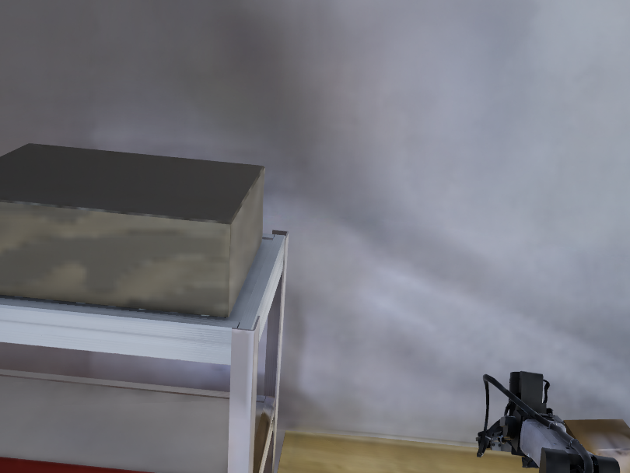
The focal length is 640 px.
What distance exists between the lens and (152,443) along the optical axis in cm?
114.8

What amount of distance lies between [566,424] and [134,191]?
0.896m

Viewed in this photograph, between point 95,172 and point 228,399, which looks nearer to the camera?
point 95,172

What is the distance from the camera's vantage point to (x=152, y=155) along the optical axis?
1079 millimetres

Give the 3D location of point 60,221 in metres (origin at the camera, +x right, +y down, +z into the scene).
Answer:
(-0.329, -0.020, 0.848)

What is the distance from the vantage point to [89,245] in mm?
856

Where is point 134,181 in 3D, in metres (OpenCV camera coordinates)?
(-0.263, -0.080, 0.950)

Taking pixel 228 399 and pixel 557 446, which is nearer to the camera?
pixel 557 446

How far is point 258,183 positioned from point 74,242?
0.293 m

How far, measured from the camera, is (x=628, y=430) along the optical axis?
47.52 inches

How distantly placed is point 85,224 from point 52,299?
0.127 m

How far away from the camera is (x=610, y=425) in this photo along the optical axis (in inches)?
47.99

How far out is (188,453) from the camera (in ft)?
3.702

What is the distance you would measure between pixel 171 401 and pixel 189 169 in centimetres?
48.9

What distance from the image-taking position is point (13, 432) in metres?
1.154

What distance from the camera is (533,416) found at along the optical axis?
0.973 m

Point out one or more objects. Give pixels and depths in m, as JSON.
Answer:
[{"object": "carton", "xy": [62, 251], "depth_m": 0.864}]

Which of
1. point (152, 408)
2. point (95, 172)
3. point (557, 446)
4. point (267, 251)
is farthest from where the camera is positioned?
point (152, 408)
